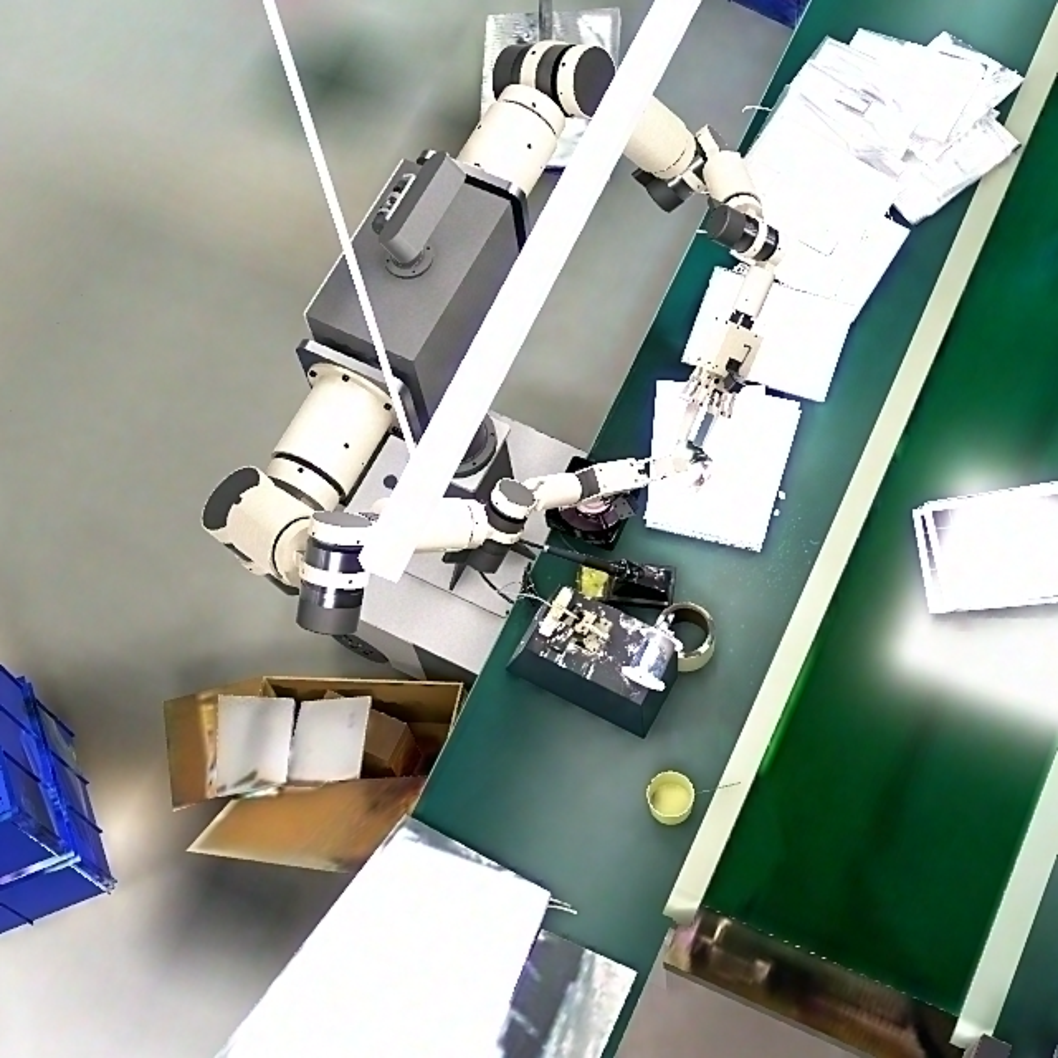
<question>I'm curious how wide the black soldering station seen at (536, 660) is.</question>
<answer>0.8 feet</answer>
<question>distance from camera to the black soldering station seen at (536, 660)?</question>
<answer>8.7 feet</answer>
